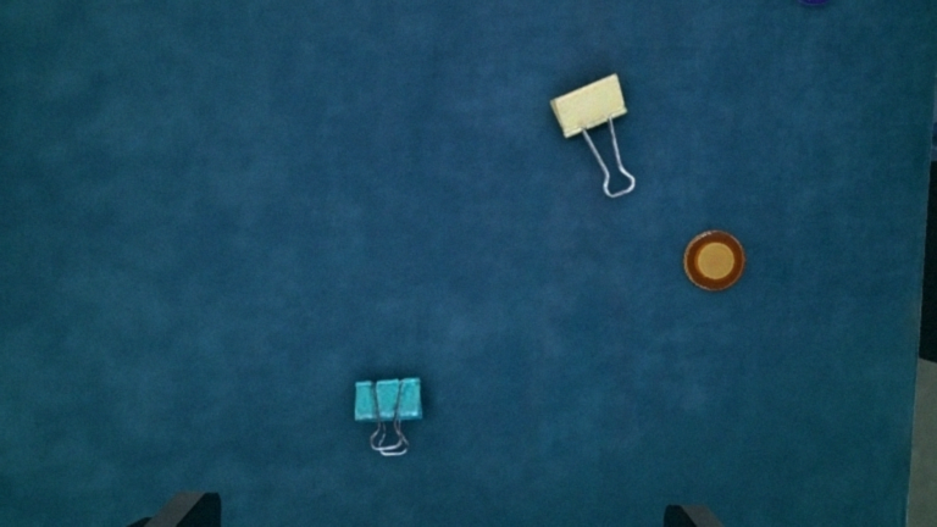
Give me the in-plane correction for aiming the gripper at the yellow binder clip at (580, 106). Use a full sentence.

For the TCP to aim directly at the yellow binder clip at (580, 106), the required in-plane correction is 6.4cm to the right and 11.7cm up.

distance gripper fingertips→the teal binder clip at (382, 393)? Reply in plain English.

Straight-line range from the fingertips to the teal binder clip at (382, 393): 21.2cm.

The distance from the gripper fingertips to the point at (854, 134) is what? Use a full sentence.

Right now, the point at (854, 134) is 31.2cm from the gripper tips.

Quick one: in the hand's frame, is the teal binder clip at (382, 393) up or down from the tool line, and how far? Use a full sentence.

In the gripper's own frame, the vertical correction needed to align with the teal binder clip at (382, 393) is 2.3cm down.

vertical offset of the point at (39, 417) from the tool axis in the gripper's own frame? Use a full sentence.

For the arm to point straight at the point at (39, 417), its up/down shift in the gripper frame is 3.7cm down.

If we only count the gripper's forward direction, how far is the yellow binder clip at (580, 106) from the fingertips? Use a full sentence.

For the fingertips to be even with the yellow binder clip at (580, 106), the arm must advance 20.3cm.

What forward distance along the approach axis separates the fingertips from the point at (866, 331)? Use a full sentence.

To be level with the point at (866, 331), the gripper must still advance 21.3cm.

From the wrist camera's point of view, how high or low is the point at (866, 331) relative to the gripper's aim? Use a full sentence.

In the gripper's own frame, the point at (866, 331)'s up/down displacement from the approach line is 0.6cm up.

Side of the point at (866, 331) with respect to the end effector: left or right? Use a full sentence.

To bring the tool in line with the point at (866, 331), nudge it right.

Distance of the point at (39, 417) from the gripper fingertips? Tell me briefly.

Straight-line range from the fingertips to the point at (39, 417): 30.3cm.

